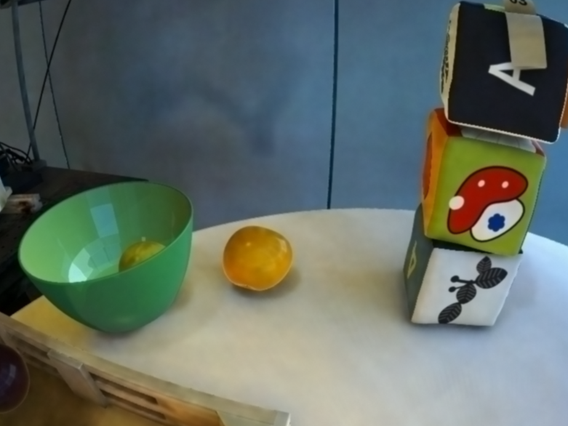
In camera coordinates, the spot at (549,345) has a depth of 9.6 inches.
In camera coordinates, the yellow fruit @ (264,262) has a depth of 11.4 inches.
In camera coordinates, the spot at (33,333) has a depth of 7.6 inches.
